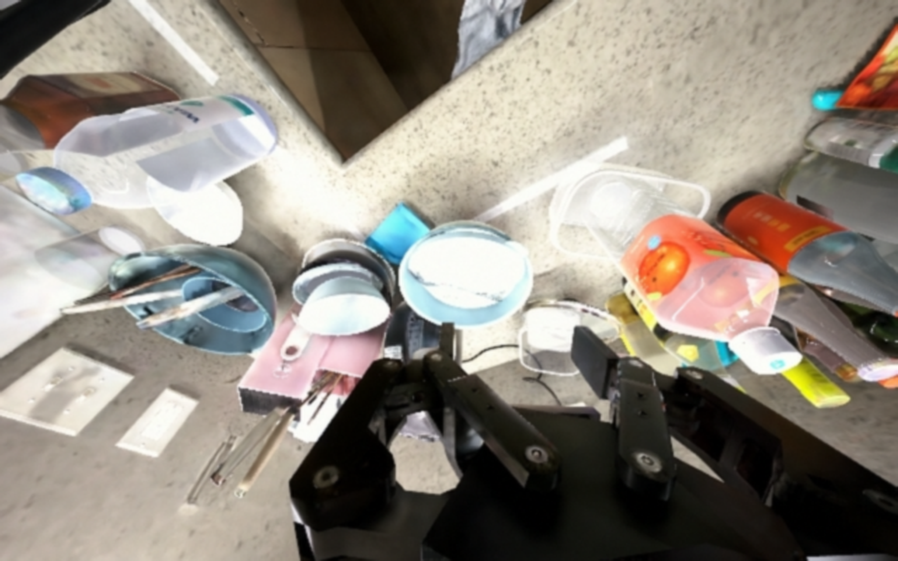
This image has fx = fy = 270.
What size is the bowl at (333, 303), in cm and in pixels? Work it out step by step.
Actual size ≈ 14.1 cm
Opposite edges: (303, 305), (388, 305)
Size in pixels = 388 - 303 = 85 px
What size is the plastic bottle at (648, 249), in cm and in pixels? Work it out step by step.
Actual size ≈ 26.2 cm
Opposite edges: (585, 205), (763, 328)
Size in pixels = √((763 - 585)² + (328 - 205)²) = 216 px
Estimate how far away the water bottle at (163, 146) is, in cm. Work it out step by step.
Actual size ≈ 9.4 cm
Opposite edges: (157, 105), (173, 203)
Size in pixels = √((173 - 157)² + (203 - 105)²) = 99 px
Depth = focal length · actual size / size in pixels = 270 · 9.4 / 99 = 25.6 cm
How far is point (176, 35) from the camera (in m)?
0.336
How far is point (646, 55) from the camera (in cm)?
33.1
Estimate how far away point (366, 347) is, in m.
0.550
